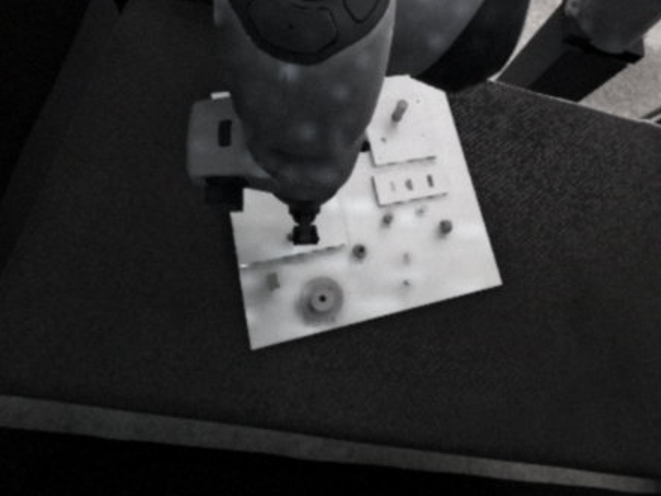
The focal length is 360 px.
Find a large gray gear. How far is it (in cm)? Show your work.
Pixel: (318, 284)
Endpoints: (308, 316), (335, 282)
Apparent span = √((335 − 308)² + (316 − 282)²) = 43 px
True span ≈ 5.9 cm
Depth = focal length × true span ÷ apparent span = 360 × 5.9 ÷ 43 = 49.4 cm
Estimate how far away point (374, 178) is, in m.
0.564
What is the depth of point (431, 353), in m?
0.531
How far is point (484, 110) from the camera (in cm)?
65.5
